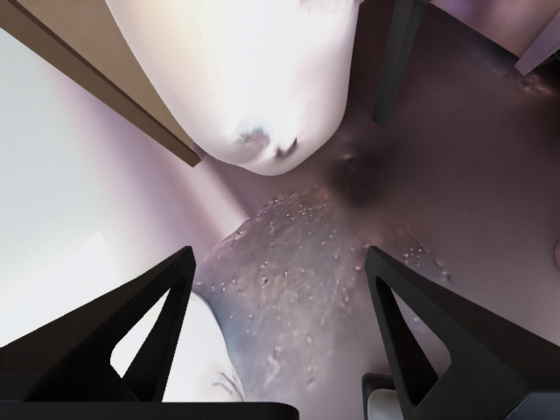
Q1. How far are the tips of the gripper jaws from the spot at <182, 41>, in metres? Format: JSON
A1. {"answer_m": 0.375}

Q2. How far are the tips of the gripper jaws from the spot at <280, 23>, in metres? Format: JSON
A2. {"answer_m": 0.429}

Q3. How far are the tips of the gripper jaws from the spot at <190, 16>, in metres? Format: JSON
A3. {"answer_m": 0.372}

